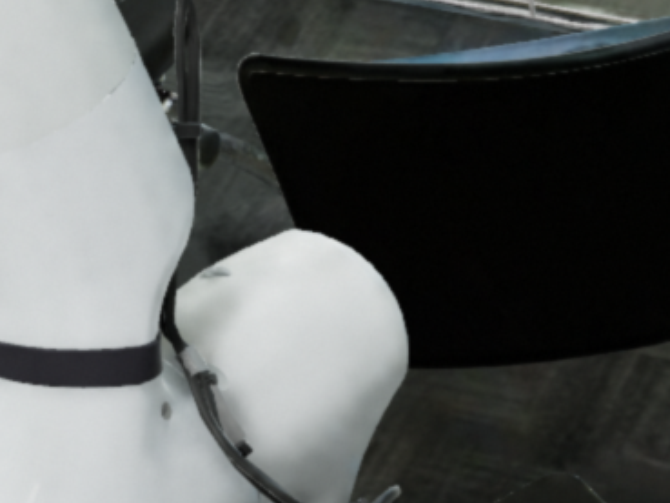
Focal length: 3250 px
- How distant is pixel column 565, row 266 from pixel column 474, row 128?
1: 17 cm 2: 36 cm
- 1
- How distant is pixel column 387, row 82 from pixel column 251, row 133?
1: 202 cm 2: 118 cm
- 2
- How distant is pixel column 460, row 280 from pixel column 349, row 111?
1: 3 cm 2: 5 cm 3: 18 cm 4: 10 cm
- 3
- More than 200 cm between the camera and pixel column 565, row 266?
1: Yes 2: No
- 1
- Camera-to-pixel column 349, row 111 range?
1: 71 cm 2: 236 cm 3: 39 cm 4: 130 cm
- 2
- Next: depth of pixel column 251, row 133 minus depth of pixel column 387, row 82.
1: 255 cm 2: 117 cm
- 2
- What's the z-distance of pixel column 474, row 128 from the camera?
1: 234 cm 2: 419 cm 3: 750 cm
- 1
